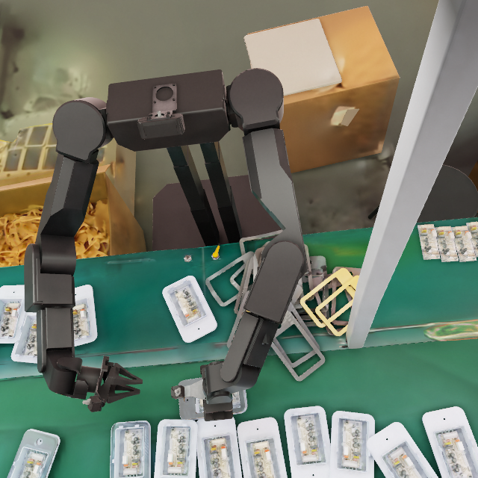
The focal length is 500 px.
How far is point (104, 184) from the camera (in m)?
2.00
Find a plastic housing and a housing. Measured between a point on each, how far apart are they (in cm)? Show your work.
Plastic housing: pixel (33, 458), depth: about 129.2 cm
Housing: pixel (310, 444), depth: about 123.9 cm
Gap across the image: about 70.7 cm
Depth gap = 129.2 - 123.9 = 5.3 cm
Straight-line distance = sqrt(gap across the image^2 + depth gap^2) = sqrt(70.7^2 + 5.3^2) = 70.9 cm
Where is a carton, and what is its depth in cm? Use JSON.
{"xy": [320, 119], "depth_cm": 211.3}
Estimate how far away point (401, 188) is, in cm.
58.1
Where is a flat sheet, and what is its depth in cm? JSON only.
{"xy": [302, 50], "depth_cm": 207.3}
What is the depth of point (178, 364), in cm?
137.2
